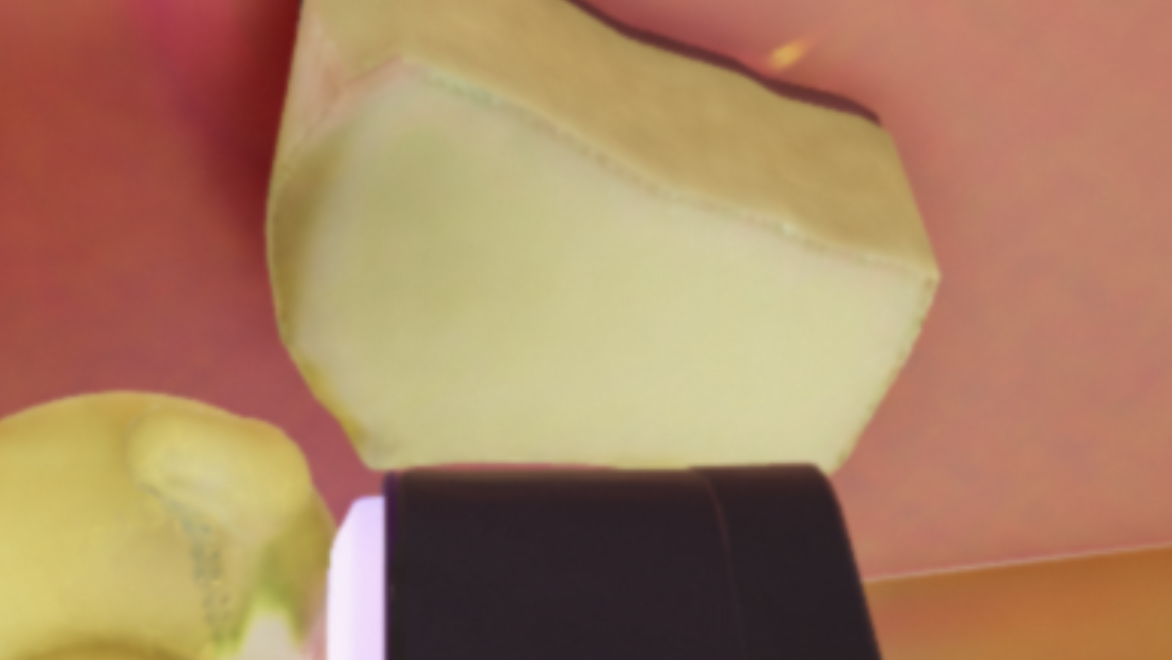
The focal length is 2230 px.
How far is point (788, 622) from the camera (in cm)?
11.9
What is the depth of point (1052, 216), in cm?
22.0
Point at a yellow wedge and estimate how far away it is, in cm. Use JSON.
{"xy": [534, 152], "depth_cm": 18.4}
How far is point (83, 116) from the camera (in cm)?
21.0
